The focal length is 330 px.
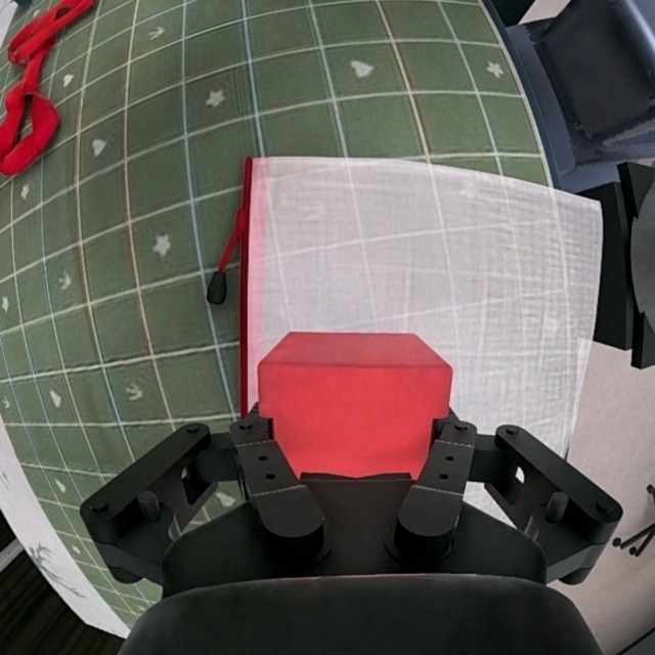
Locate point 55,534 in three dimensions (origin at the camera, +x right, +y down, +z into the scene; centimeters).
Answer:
(-33.8, 25.8, 24.6)

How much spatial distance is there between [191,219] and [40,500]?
37.3 centimetres

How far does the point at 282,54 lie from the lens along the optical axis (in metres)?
0.168

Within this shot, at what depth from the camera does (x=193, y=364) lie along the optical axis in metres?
0.202

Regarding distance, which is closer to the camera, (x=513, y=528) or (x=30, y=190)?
(x=513, y=528)

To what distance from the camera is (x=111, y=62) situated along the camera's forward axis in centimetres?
16.8

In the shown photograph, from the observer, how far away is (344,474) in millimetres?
122

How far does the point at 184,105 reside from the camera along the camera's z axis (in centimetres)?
17.6

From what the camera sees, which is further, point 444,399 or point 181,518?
point 444,399

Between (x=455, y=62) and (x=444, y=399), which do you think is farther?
(x=455, y=62)

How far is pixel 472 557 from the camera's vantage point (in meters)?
0.050

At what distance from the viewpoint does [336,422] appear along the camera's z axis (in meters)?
0.118

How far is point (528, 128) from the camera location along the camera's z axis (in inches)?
6.68

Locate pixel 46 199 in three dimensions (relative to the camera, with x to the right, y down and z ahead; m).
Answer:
(-0.236, -0.108, 0.187)

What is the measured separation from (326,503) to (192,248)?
174mm

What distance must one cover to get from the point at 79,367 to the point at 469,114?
0.343 metres

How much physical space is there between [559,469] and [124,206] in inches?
10.66
